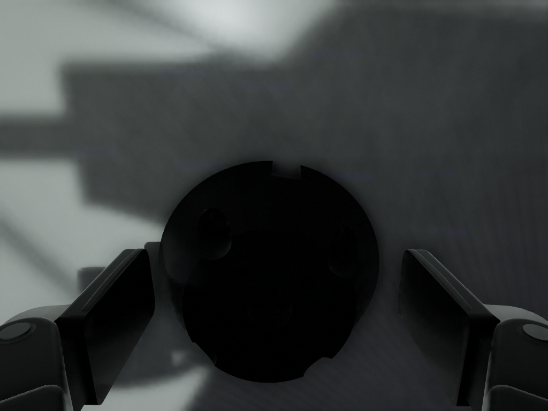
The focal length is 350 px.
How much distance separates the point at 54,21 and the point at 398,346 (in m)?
0.150

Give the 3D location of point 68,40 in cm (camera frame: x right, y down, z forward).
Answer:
(-5.7, -4.6, 9.9)

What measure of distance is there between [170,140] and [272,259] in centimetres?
4.8

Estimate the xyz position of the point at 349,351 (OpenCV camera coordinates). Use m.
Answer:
(0.027, 0.053, 0.128)

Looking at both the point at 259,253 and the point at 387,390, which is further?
the point at 387,390

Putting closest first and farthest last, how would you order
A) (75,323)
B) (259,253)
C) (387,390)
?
1. (75,323)
2. (259,253)
3. (387,390)

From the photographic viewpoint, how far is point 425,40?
0.101 metres

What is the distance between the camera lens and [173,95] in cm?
10.3

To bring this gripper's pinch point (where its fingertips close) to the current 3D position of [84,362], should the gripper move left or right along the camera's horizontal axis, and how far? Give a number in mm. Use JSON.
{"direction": "left", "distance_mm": 38}

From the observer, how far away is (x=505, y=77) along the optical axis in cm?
10.4

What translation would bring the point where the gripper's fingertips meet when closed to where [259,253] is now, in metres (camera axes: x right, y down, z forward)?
(-0.004, -0.007, -0.024)

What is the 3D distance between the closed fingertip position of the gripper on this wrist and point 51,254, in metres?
0.073

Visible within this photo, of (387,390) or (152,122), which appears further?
(387,390)

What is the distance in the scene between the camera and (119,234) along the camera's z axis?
11.4 centimetres

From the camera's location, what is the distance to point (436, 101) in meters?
0.105

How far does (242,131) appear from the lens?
106 millimetres

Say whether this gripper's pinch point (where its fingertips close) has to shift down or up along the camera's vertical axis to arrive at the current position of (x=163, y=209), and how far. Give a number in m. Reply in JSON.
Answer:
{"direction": "up", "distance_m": 0.018}

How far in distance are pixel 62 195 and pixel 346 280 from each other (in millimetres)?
90

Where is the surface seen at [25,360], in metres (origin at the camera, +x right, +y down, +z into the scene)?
(-0.038, 0.023, 0.054)

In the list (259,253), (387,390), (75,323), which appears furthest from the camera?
(387,390)

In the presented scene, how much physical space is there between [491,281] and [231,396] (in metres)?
0.102

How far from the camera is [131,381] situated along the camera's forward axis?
13.0 cm

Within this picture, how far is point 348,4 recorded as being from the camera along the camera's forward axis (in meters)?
0.098

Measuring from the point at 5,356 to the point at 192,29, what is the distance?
8.7 cm

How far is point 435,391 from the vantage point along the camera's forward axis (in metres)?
0.133

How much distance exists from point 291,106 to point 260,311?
69 millimetres

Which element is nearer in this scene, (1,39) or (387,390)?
(1,39)
